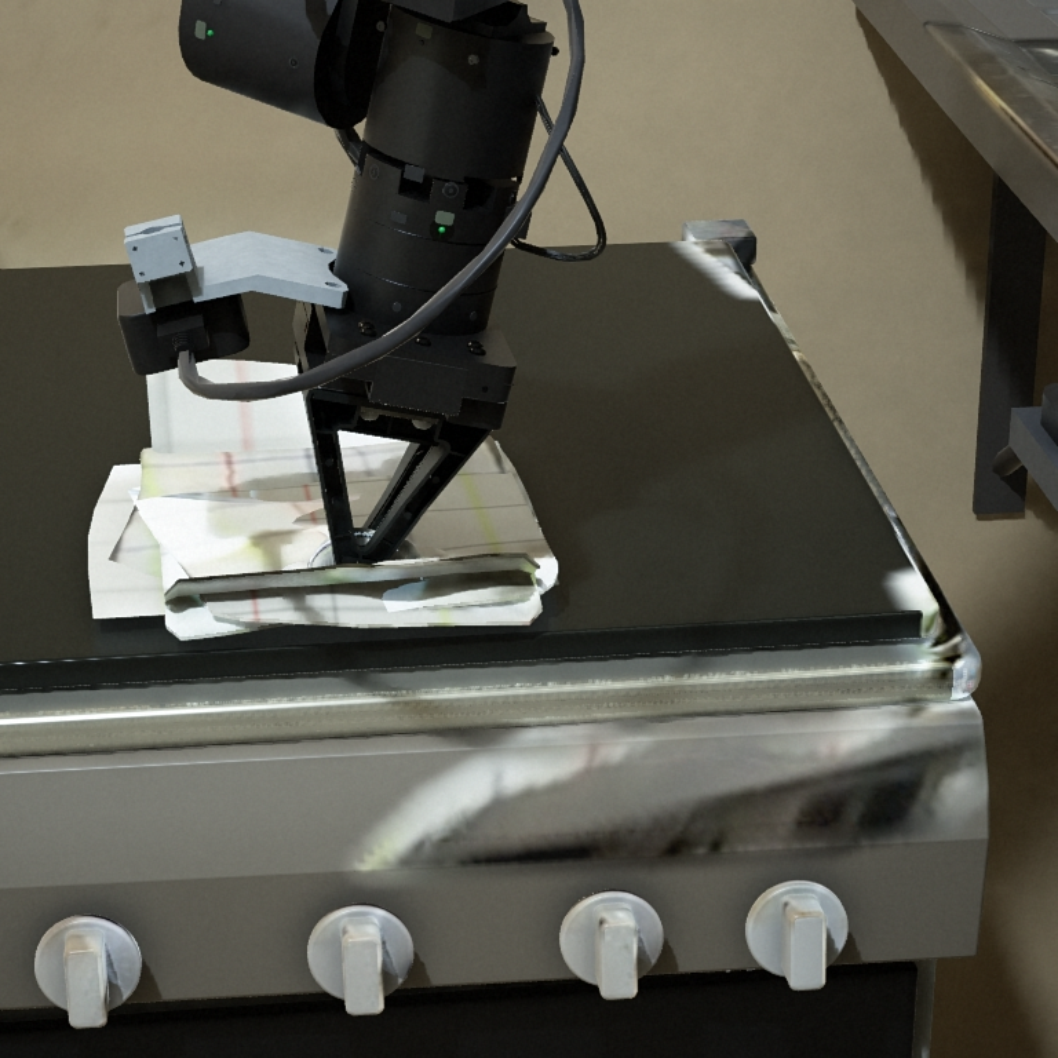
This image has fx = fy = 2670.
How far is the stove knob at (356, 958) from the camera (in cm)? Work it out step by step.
Real size ≈ 3.8 cm
Edge pixels: (326, 991), (397, 916)
Apparent size = √((397 - 326)² + (991 - 916)²) = 103 px
Distance from the camera = focal length × real size / apparent size = 2670 × 3.8 / 103 = 98.5 cm
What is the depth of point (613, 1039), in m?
1.016
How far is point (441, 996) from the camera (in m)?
1.004
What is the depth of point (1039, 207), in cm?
108.2
